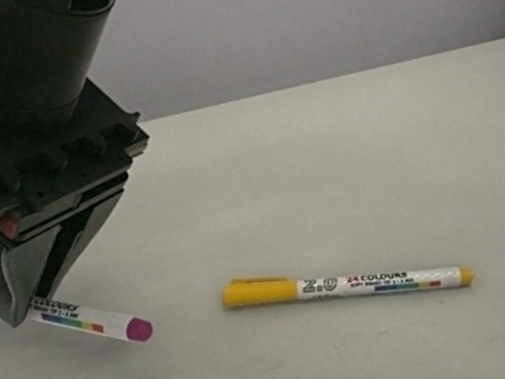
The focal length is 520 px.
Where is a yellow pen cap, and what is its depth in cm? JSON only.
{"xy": [242, 290], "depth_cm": 29.1}
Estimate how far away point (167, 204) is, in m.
0.42
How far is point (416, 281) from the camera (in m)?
0.28
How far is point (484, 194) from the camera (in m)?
0.37
